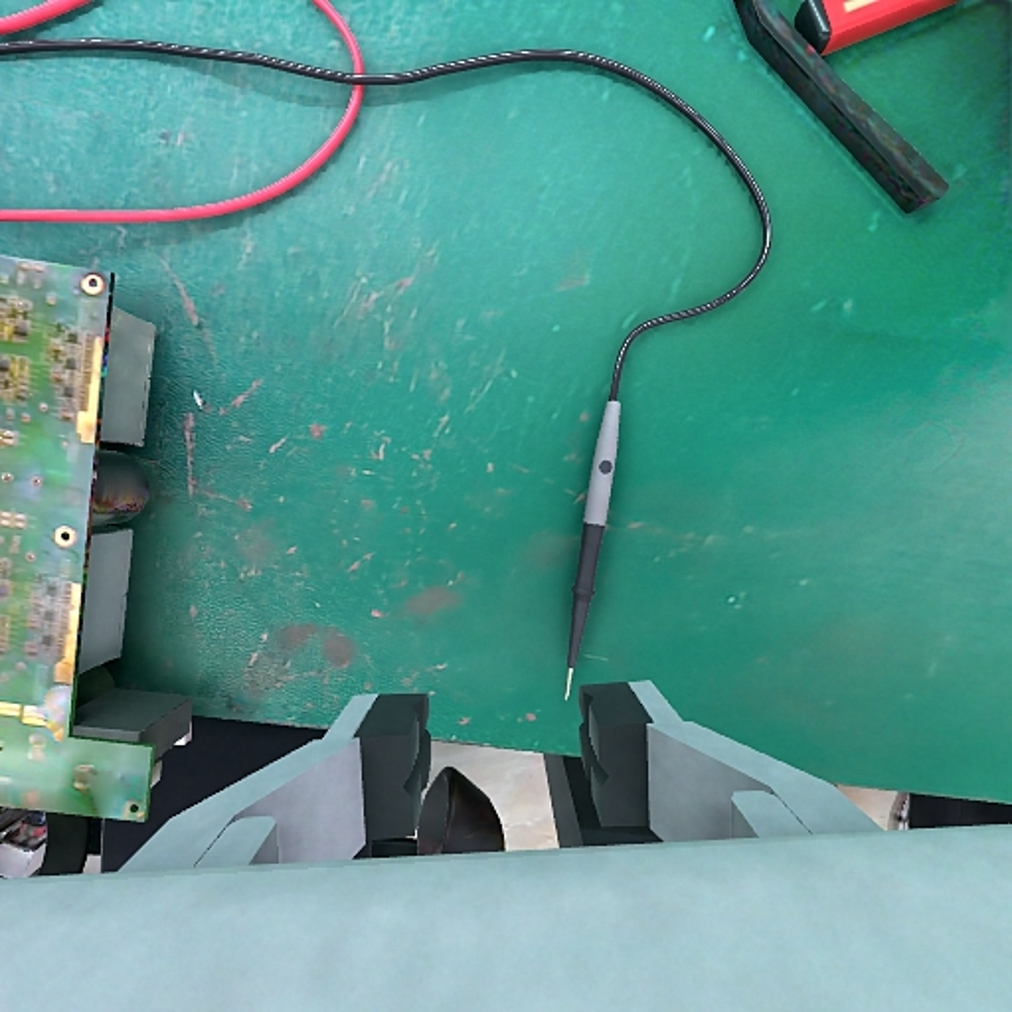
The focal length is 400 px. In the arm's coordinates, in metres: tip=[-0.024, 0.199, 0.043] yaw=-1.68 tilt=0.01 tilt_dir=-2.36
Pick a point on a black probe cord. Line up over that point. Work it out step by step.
Black probe cord: pixel (734, 157)
Spot straight below the gripper: (500, 593)
Offset right in the picture: about 0.110 m
Offset up in the picture: about 0.190 m
Picture right, in the arm's axes = (cos(yaw), sin(yaw)) = (cos(-1.68), sin(-1.68)) = (-0.109, -0.994)
Picture up, in the arm's axes = (-sin(yaw), cos(yaw)) = (0.994, -0.109)
Move = offset right * picture right + offset up * picture up = 0.110 * (-0.109, -0.994) + 0.190 * (0.994, -0.109) = (0.177, -0.130) m
Goal = tip + move = (-0.024, 0.199) + (0.177, -0.130) = (0.153, 0.069) m
Length of the move = sqrt(0.177^2 + (-0.130)^2) = 0.220 m
Lined up before the move (within 0.02 m)? 0.220 >= 0.02, so no
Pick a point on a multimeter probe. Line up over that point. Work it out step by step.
Multimeter probe: pixel (595, 503)
Spot straight below the gripper: (500, 593)
Offset right in the picture: about 0.044 m
Offset up in the picture: about 0.041 m
Picture right, in the arm's axes = (cos(yaw), sin(yaw)) = (cos(-1.68), sin(-1.68)) = (-0.109, -0.994)
Picture up, in the arm's axes = (-sin(yaw), cos(yaw)) = (0.994, -0.109)
Move = offset right * picture right + offset up * picture up = 0.044 * (-0.109, -0.994) + 0.041 * (0.994, -0.109) = (0.036, -0.048) m
Goal = tip + move = (-0.024, 0.199) + (0.036, -0.048) = (0.012, 0.151) m
Length of the move = sqrt(0.036^2 + (-0.048)^2) = 0.060 m
Lined up before the move (within 0.02 m)? 0.060 >= 0.02, so no
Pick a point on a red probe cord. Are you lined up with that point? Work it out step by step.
Red probe cord: pixel (34, 216)
Spot straight below the gripper: (500, 593)
Offset right in the picture: about -0.180 m
Offset up in the picture: about 0.164 m
Picture right, in the arm's axes = (cos(yaw), sin(yaw)) = (cos(-1.68), sin(-1.68)) = (-0.109, -0.994)
Picture up, in the arm's axes = (-sin(yaw), cos(yaw)) = (0.994, -0.109)
Move = offset right * picture right + offset up * picture up = -0.180 * (-0.109, -0.994) + 0.164 * (0.994, -0.109) = (0.183, 0.161) m
Goal = tip + move = (-0.024, 0.199) + (0.183, 0.161) = (0.159, 0.360) m
Length of the move = sqrt(0.183^2 + 0.161^2) = 0.244 m
Lined up (within 0.02 m)? 0.244 >= 0.02, so no
